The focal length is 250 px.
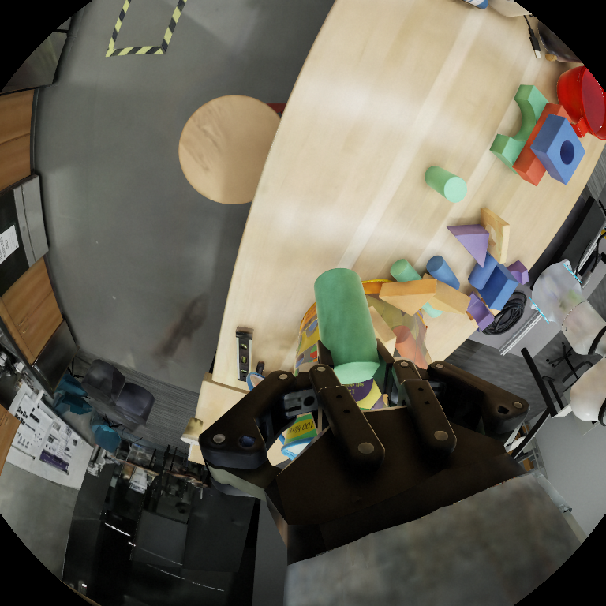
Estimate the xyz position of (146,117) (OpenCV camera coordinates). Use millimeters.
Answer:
(-907, -1072, 997)

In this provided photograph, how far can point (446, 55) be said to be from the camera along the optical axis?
19.7 cm

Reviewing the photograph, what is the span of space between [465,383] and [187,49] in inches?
65.99

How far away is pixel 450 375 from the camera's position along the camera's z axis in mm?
105

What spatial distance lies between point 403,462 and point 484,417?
4.8cm

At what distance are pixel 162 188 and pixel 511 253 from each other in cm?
170.2

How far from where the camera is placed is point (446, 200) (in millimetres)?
355

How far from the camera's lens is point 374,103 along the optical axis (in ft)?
0.886

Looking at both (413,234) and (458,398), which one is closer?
(458,398)

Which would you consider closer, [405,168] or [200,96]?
[405,168]

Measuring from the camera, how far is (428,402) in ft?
0.268

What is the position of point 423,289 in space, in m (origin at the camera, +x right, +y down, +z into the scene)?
(0.200, -0.023, 0.391)

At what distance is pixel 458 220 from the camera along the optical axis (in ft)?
1.231

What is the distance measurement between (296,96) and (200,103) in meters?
1.187

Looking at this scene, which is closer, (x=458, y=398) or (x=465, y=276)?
(x=458, y=398)

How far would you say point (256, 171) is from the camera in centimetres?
66.4

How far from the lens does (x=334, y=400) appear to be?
0.290 feet
